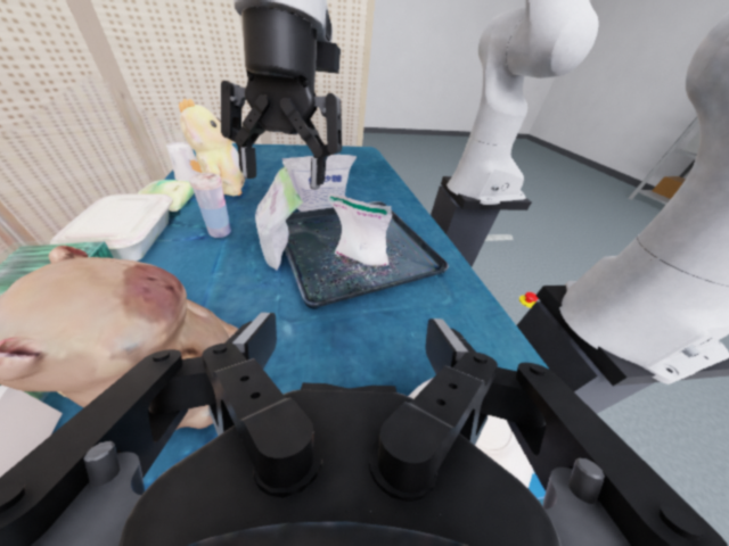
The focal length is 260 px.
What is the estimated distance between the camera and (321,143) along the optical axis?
1.035 feet

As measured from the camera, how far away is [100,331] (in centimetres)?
17.0

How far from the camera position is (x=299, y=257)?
0.493m

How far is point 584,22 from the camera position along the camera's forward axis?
465 millimetres

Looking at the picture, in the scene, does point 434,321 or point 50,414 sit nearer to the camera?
point 434,321

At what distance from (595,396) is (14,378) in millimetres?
675

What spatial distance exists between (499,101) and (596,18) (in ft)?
0.583

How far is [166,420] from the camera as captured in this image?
0.287 ft

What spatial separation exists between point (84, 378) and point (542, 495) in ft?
1.222

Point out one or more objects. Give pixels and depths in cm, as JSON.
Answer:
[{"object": "white bag", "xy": [285, 192], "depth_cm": 42.1}, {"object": "clear cylindrical container", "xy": [218, 208], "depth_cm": 47.9}]

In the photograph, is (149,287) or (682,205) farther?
(682,205)

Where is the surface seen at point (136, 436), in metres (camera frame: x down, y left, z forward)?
(0.046, 0.065, 0.070)

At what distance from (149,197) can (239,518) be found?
0.644 m

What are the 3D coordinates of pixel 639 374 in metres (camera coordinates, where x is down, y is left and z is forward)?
(0.134, -0.362, 0.357)

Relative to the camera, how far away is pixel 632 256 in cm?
35.0

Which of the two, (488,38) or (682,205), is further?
(488,38)

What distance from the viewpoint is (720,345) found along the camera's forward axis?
16.11 inches

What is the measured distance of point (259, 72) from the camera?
0.262m
